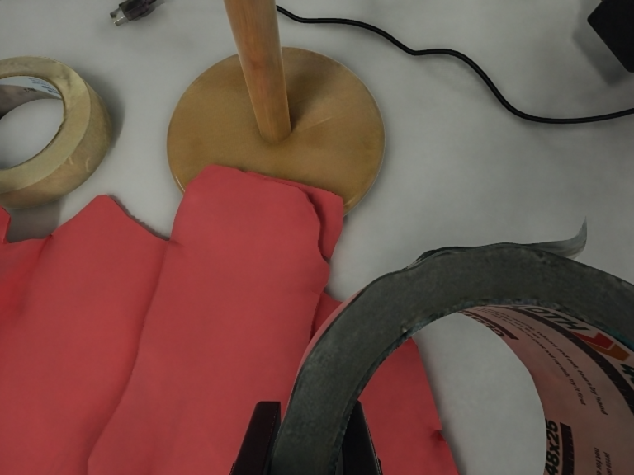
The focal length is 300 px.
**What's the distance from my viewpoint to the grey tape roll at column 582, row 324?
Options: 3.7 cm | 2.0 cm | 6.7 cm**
6.7 cm

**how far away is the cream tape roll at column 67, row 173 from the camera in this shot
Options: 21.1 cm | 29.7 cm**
21.1 cm

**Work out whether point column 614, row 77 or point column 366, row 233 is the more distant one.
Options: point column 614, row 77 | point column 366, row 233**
point column 614, row 77

